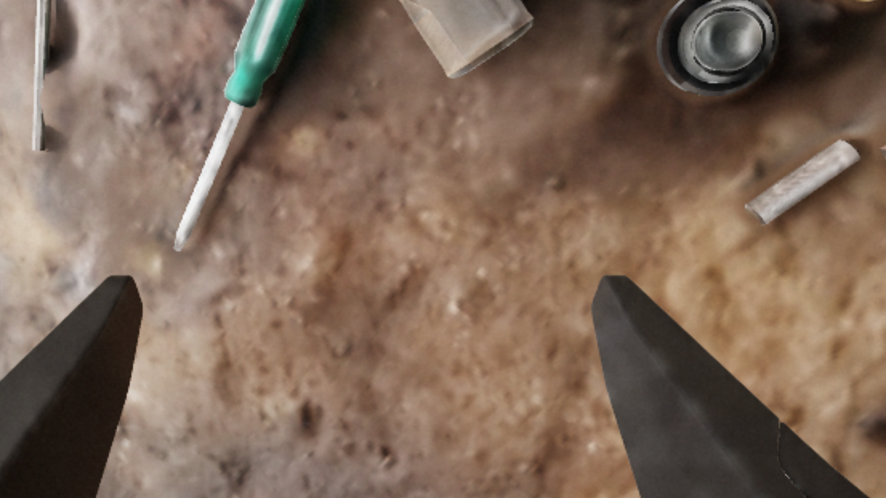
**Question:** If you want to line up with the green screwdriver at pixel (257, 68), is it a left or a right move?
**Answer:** Left.

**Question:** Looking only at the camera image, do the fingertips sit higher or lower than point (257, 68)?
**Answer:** Lower.

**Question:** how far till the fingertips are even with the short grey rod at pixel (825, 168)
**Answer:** 4 in.

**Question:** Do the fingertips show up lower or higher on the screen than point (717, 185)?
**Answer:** Lower.

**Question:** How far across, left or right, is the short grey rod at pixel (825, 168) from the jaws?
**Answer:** Right by 7 in.

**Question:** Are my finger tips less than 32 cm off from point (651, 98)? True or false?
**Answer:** True.

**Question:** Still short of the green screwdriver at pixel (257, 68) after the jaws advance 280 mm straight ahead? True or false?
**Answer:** False.

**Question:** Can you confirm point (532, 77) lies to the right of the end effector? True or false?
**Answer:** True.

